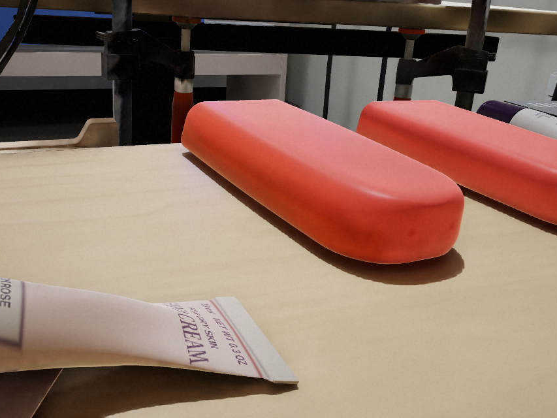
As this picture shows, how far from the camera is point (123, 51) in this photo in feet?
1.841

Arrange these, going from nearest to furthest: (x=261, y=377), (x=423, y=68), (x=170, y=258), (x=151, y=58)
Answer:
(x=261, y=377) → (x=170, y=258) → (x=151, y=58) → (x=423, y=68)

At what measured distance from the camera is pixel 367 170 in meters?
0.146

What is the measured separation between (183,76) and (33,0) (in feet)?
0.730

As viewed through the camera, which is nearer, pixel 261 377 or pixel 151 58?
pixel 261 377

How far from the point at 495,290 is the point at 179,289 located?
0.071m

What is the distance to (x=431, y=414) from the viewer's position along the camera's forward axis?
89 mm

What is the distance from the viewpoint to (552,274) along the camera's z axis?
0.139 metres

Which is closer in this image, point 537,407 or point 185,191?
point 537,407

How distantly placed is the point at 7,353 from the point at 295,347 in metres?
0.049

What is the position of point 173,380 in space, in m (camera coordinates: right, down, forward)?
(-0.017, 0.028, 0.092)

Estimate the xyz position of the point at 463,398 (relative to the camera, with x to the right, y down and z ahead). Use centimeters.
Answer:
(3.0, 3.1, 9.3)

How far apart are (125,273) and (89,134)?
372mm

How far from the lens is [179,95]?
613 mm

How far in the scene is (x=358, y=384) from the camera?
0.311 ft

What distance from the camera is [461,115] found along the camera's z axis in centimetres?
22.7

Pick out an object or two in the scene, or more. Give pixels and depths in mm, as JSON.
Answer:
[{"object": "red case", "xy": [260, 149], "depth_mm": 167}]

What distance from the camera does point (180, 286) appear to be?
12.2 centimetres
